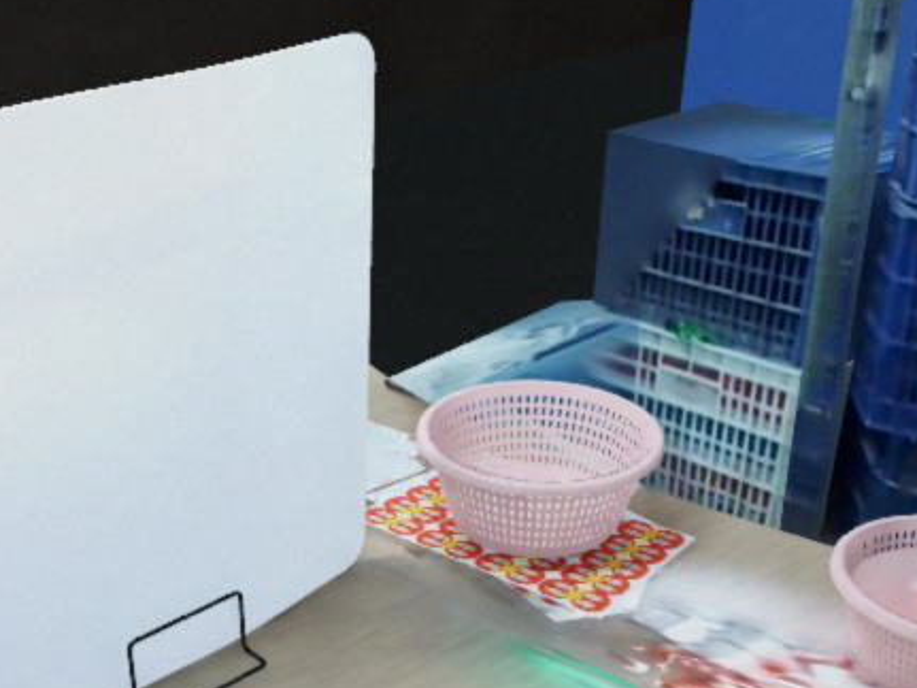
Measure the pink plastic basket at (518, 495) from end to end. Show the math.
Actual span ≈ 25.7 cm
Edges: (436, 468), (654, 468)
Span in pixels = 654 − 436 = 218 px
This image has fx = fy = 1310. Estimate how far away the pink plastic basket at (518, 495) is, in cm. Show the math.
Depth = focal length × actual span ÷ span in pixels = 1310 × 25.7 ÷ 218 = 154.4 cm
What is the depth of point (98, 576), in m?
1.316
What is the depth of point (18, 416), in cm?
117.5
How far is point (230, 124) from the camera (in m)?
1.215
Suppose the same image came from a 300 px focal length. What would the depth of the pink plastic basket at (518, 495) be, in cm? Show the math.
Depth = focal length × actual span ÷ span in pixels = 300 × 25.7 ÷ 218 = 35.4 cm
